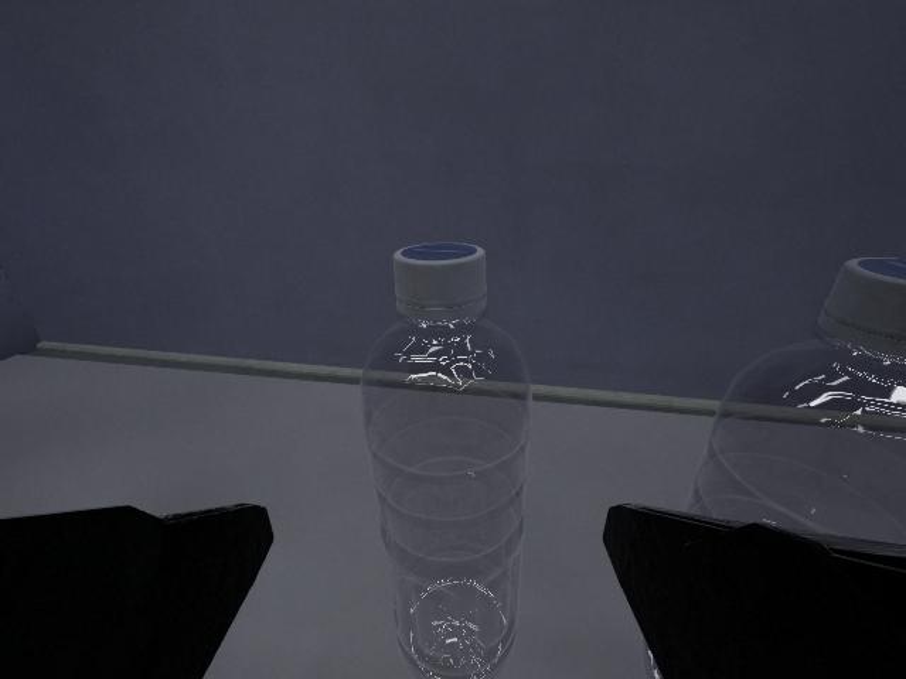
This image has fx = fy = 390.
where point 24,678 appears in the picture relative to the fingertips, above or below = below
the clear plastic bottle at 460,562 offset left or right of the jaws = right: 0.8 cm
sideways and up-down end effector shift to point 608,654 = right: 8.6 cm, then down: 15.8 cm
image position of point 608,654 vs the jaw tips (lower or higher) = lower
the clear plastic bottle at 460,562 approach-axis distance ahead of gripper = 2.6 cm
